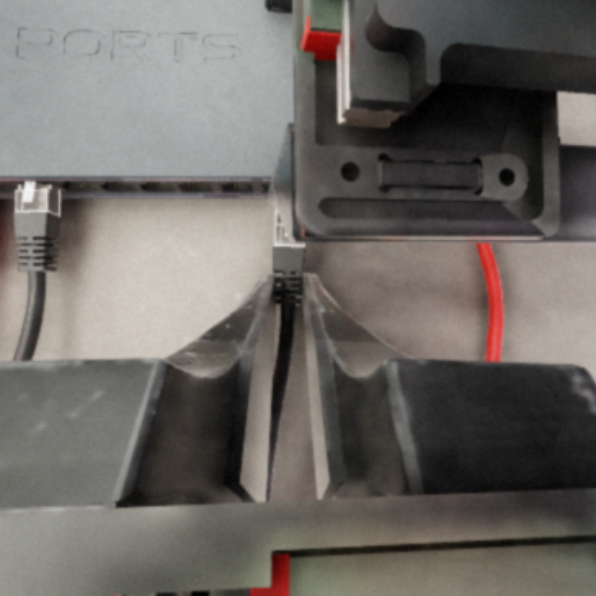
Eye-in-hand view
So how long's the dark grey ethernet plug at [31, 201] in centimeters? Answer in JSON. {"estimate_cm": 3.3}
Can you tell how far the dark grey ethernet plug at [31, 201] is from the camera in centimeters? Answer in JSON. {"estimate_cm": 14.2}
